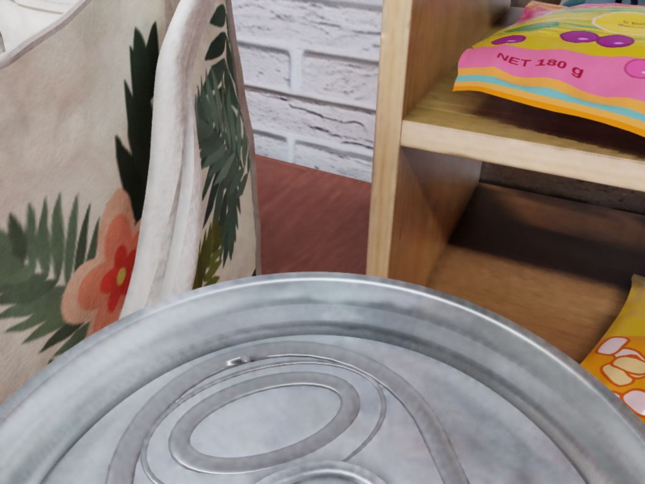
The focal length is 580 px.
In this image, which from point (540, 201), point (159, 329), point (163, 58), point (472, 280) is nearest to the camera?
point (159, 329)

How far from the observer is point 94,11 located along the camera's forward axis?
10.8 centimetres

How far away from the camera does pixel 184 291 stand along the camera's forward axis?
128 millimetres

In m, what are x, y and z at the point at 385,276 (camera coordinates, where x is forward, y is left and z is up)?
(0.285, -0.031, -0.017)

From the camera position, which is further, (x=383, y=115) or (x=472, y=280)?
(x=472, y=280)

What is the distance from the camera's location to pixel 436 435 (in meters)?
0.049

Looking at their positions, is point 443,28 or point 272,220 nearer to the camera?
point 443,28

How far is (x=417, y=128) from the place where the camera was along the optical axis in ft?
0.788

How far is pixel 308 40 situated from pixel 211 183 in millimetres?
390

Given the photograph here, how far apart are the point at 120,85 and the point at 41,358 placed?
0.061 meters

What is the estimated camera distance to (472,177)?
47.8 cm

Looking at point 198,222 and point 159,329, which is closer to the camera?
point 159,329

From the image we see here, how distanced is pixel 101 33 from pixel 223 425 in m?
0.091

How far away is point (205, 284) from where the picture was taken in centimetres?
21.2

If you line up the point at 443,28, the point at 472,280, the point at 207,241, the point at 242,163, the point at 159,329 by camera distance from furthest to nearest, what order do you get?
the point at 472,280
the point at 443,28
the point at 242,163
the point at 207,241
the point at 159,329

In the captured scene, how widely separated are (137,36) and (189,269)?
55mm

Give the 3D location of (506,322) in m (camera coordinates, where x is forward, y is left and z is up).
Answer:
(0.054, -0.017, -0.008)

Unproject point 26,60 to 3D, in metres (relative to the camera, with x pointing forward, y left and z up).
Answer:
(0.089, 0.046, 0.028)

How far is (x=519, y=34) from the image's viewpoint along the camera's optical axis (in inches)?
9.84

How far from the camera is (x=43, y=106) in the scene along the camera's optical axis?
0.320 ft

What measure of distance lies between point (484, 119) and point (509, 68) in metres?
0.024

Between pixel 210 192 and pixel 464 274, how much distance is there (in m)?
0.245

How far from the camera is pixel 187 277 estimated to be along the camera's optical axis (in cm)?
12.9
